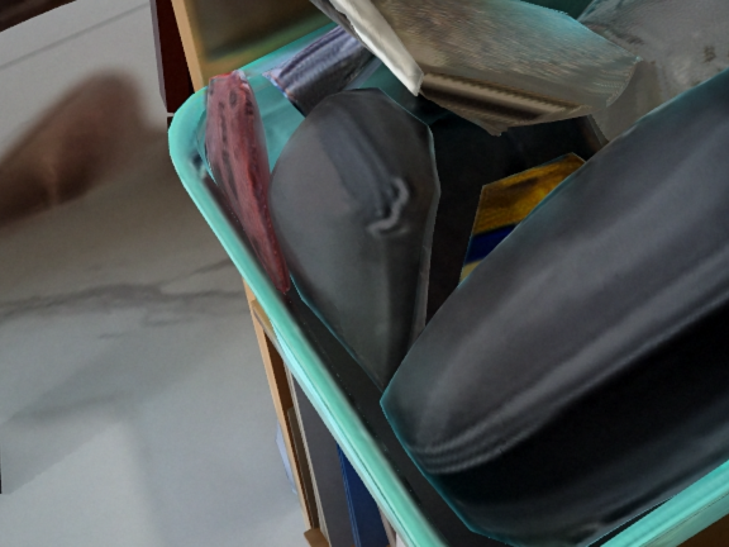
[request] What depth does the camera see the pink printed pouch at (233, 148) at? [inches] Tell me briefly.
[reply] About 11.9 inches from the camera.
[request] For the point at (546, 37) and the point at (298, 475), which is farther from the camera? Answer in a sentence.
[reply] The point at (298, 475) is the more distant one.
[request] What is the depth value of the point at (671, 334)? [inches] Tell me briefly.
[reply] Looks like 9.8 inches.
